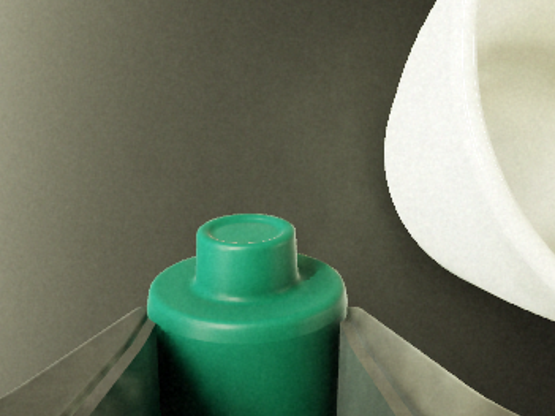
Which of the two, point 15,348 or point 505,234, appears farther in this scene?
point 15,348

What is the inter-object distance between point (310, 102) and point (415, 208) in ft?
0.183

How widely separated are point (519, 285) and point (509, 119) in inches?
3.71

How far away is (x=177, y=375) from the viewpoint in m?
0.093

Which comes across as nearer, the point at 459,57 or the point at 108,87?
the point at 459,57

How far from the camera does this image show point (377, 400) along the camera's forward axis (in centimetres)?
7.1

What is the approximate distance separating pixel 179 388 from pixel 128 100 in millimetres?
144

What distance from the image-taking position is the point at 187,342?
0.299 feet

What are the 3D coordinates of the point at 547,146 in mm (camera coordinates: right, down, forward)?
(62, -14, 232)

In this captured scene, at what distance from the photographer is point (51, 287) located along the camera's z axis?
0.225 meters

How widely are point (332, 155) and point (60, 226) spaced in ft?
0.209

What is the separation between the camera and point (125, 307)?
226 mm

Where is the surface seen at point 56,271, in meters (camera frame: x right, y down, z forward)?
(-0.050, 0.014, 0.226)

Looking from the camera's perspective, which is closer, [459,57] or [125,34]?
[459,57]

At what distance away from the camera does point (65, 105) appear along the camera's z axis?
22.9 cm

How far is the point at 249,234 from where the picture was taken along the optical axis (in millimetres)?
96

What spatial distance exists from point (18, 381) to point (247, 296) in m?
0.144

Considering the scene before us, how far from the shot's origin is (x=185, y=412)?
0.094m

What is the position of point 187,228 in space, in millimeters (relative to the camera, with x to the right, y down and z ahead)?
(-20, 5, 228)

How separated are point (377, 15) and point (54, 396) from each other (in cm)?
18.3

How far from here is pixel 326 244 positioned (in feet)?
0.757
